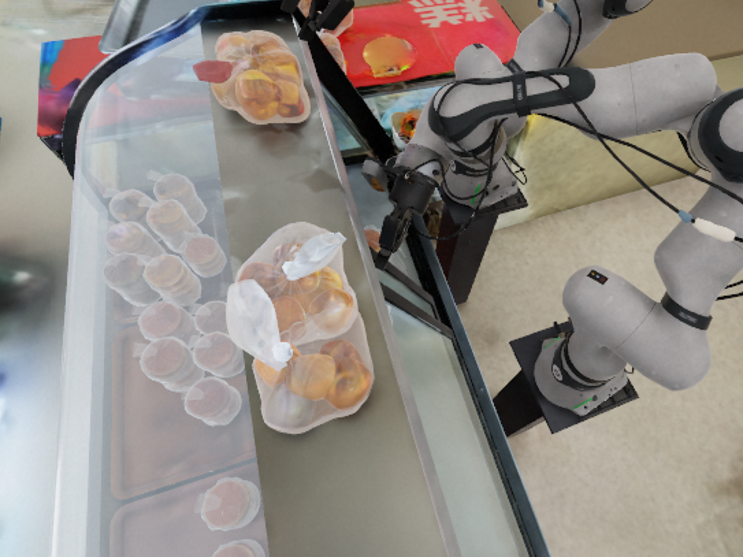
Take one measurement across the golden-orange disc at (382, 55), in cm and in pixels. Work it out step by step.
Physical size ≈ 15.9 cm
Edges: (363, 59), (415, 50)
Size in pixels = √((415 - 363)² + (59 - 50)²) = 53 px
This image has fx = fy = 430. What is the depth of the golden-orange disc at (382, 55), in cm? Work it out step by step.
Depth = focal length × physical size / size in pixels = 430 × 15.9 / 53 = 129.0 cm
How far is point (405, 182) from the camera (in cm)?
78.8
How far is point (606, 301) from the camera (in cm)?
69.6
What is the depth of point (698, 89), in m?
0.607
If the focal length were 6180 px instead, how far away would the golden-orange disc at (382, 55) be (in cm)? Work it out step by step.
Depth = focal length × physical size / size in pixels = 6180 × 15.9 / 53 = 1854.0 cm
